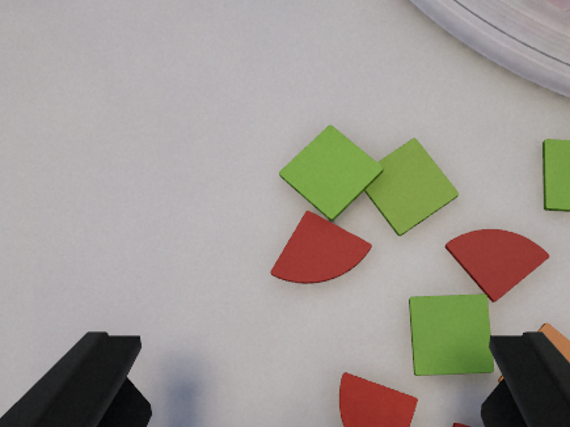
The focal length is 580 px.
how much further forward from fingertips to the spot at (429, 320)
roughly 43 millimeters
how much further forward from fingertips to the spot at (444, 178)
roughly 72 millimeters
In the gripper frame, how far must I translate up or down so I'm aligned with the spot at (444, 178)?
up 26 millimeters
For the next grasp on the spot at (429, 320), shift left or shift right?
right
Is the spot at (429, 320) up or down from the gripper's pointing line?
down
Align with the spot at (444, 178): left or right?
right
